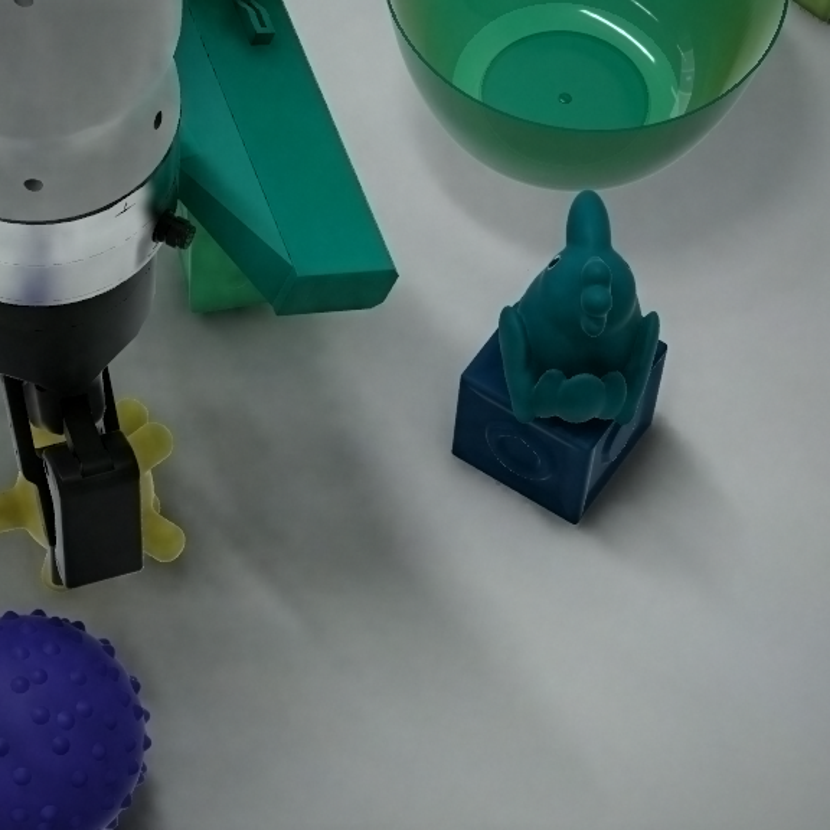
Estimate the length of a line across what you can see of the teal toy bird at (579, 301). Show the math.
Real size ≈ 8.0 cm
Edges: (577, 421), (581, 191)
Size in pixels = √((581 − 577)² + (421 − 191)²) = 230 px
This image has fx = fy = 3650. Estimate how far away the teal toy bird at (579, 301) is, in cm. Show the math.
Distance = focal length × real size ÷ size in pixels = 3650 × 8.0 ÷ 230 = 127.0 cm
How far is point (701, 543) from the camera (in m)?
1.316
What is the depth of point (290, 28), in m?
1.179
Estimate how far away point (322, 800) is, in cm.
125.9
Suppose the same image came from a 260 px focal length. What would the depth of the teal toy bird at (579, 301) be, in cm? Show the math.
Distance = focal length × real size ÷ size in pixels = 260 × 8.0 ÷ 230 = 9.0 cm
